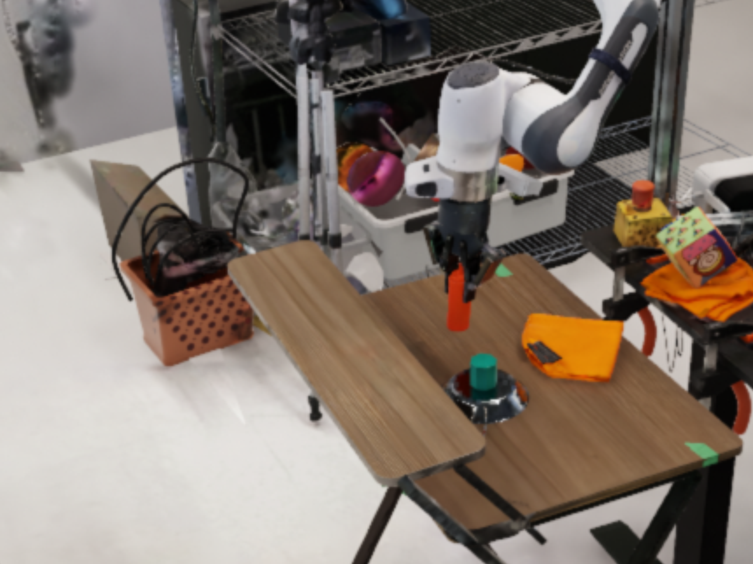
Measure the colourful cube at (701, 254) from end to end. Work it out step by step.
Real size ≈ 10.3 cm
Edge pixels: (677, 220), (715, 274)
Size in pixels = sqrt((715 - 677)^2 + (274 - 220)^2) = 66 px
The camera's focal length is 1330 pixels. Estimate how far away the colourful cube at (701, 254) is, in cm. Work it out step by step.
Depth = focal length * real size / size in pixels = 1330 * 10.3 / 66 = 207.6 cm
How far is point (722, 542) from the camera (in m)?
2.33
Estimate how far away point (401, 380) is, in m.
1.80
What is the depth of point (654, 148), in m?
2.28
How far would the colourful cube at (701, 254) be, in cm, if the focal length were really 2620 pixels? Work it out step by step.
Depth = focal length * real size / size in pixels = 2620 * 10.3 / 66 = 408.9 cm
